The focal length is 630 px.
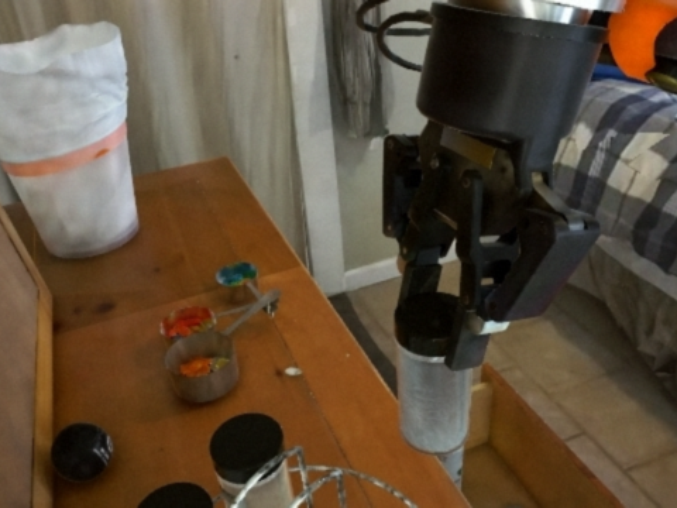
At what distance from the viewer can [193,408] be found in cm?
72.3

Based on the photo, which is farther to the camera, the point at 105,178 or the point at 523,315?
the point at 105,178

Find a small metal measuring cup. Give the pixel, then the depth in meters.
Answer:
(253, 288), 0.873 meters

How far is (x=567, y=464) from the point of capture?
78.2cm

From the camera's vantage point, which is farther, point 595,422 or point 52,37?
point 595,422

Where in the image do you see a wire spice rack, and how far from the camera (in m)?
(411, 504), 0.398 m

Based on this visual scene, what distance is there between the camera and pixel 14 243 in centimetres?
84.5

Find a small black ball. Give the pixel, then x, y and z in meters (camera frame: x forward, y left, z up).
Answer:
(75,456), at (0.623, 0.262, -0.202)

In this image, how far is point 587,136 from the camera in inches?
80.31

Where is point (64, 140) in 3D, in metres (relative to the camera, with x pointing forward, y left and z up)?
(0.917, 0.403, 0.167)

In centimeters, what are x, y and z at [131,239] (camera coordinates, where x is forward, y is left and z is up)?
(108.2, 35.7, 2.6)

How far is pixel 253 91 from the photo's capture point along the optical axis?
176.6 centimetres

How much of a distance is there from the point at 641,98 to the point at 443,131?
197.6 cm

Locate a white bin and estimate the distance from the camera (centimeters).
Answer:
(21, 91), 86.2 centimeters

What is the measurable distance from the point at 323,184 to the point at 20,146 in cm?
130.9

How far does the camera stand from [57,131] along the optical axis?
0.907 metres

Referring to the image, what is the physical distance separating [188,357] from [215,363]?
3.4 cm

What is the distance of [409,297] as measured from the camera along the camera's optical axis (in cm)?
36.0

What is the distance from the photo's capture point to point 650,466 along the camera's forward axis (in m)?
1.641

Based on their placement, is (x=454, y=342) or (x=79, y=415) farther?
(x=79, y=415)

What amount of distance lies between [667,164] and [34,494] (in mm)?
1776
